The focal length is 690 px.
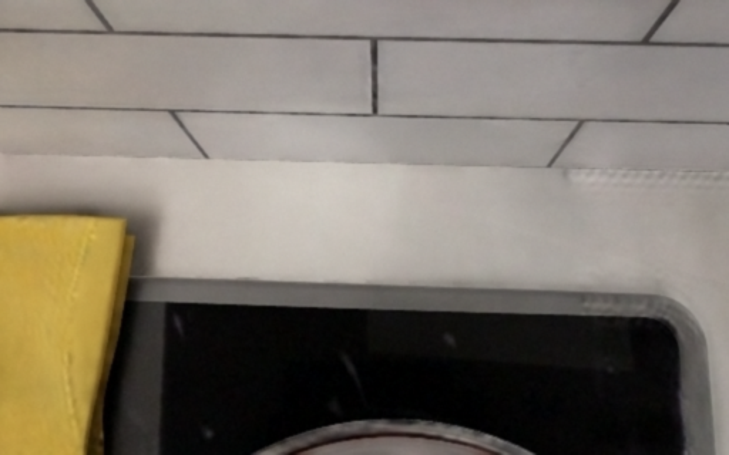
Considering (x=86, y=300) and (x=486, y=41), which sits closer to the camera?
(x=486, y=41)

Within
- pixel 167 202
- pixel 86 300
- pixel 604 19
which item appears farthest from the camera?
pixel 167 202

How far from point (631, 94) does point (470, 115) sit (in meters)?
0.036

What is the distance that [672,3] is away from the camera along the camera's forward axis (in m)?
0.113

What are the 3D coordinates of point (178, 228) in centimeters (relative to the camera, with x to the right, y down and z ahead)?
(-5.3, 0.0, 19.6)

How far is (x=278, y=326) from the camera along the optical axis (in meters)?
0.185

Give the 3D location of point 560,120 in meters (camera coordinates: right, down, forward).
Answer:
(0.047, -0.026, 0.163)

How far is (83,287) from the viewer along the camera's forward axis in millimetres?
178

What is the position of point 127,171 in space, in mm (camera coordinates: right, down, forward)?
(-69, -16, 200)

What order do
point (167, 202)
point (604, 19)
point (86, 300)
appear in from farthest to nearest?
1. point (167, 202)
2. point (86, 300)
3. point (604, 19)

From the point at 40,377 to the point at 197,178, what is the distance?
0.067m

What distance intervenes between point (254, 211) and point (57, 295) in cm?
5.6

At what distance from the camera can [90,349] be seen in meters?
0.174

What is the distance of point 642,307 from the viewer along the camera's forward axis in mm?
184

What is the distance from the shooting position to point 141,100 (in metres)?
0.160

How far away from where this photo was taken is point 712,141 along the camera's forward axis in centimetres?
17.4

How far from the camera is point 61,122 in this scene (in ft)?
0.579

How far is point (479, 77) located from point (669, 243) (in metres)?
0.087

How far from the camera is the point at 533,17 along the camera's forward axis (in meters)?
0.119

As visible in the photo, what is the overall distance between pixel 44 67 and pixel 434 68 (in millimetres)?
82

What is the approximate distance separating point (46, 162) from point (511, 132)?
0.133 meters

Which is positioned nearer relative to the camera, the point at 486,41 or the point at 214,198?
the point at 486,41

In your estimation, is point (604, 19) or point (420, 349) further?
point (420, 349)
